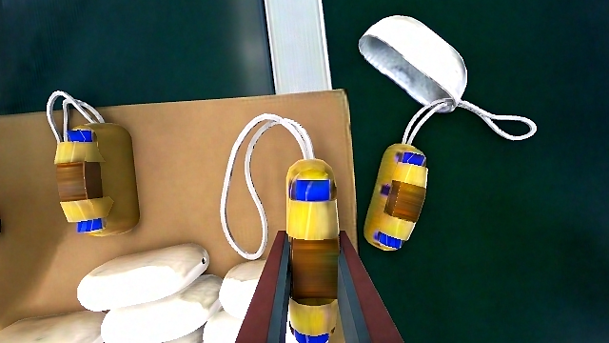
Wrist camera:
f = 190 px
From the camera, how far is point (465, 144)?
Approx. 180 millimeters
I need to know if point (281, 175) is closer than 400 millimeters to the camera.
Yes
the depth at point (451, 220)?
Approx. 182 millimeters
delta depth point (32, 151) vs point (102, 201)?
Approx. 28 millimeters
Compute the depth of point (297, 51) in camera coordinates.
Approx. 172 millimeters
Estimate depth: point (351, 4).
Approx. 177 millimeters
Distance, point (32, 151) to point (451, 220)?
Approx. 392 millimeters
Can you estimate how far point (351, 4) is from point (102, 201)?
Approx. 267 millimeters
